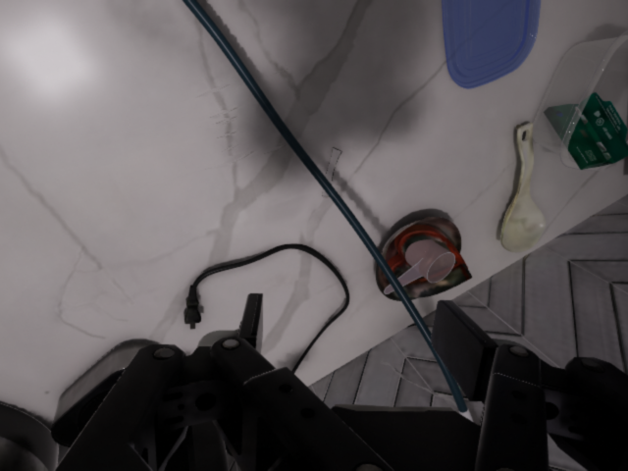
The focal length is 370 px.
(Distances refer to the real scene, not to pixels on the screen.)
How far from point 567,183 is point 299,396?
65.6cm

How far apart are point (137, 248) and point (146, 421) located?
0.345 meters

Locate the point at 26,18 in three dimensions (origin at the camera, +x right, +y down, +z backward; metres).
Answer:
(-0.221, -0.166, -0.275)

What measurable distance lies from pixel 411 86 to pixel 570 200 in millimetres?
374

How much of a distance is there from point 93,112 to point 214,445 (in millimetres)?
369

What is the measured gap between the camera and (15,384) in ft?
1.351

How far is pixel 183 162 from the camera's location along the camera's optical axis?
0.368 meters

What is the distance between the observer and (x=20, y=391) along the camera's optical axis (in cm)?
41.8

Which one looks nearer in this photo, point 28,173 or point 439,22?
point 28,173

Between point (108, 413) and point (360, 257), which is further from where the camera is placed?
point (360, 257)

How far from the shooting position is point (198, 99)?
0.347 m

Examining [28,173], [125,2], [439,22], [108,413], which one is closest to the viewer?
[108,413]

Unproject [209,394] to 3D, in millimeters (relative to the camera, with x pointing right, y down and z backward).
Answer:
(-30, 46, -106)

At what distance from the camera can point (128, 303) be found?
1.370 feet

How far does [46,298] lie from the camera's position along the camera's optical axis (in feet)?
1.246

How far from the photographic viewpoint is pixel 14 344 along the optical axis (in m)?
0.390

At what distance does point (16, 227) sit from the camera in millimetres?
338
